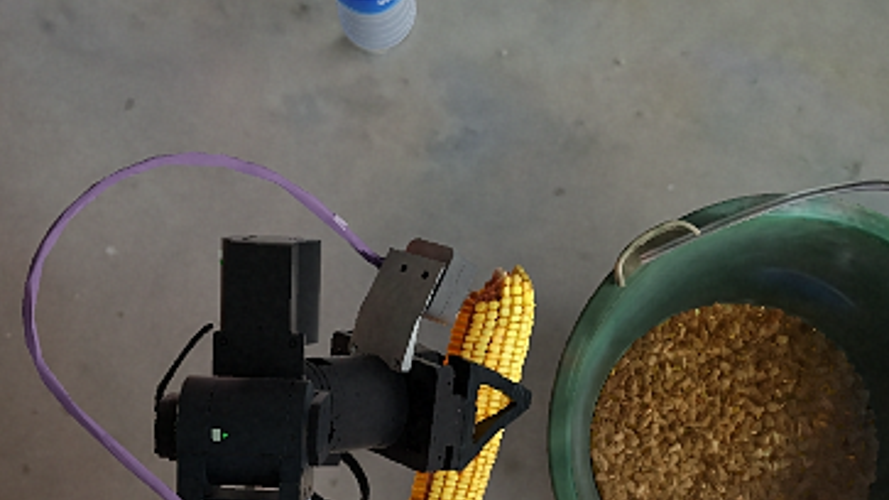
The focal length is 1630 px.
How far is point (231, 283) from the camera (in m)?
0.883
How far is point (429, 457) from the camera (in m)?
0.956
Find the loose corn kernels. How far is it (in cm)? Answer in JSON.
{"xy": [748, 412], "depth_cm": 130.1}
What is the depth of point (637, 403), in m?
1.315
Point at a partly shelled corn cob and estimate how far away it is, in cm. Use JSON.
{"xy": [439, 488], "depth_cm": 102.1}
